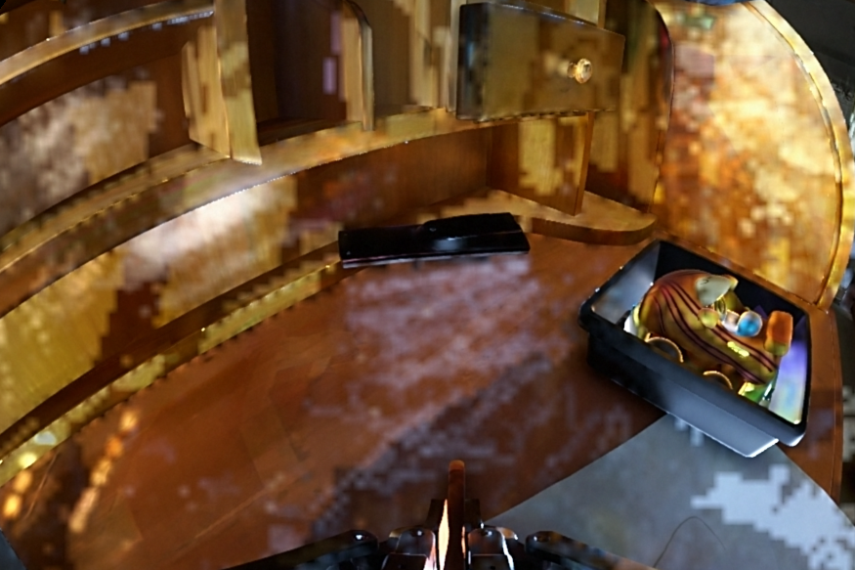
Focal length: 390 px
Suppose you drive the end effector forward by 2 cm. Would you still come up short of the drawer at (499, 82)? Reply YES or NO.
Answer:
YES.
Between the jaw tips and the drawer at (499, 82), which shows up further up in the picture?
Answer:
The drawer at (499, 82).
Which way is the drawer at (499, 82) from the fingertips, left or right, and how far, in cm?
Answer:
2.6 right
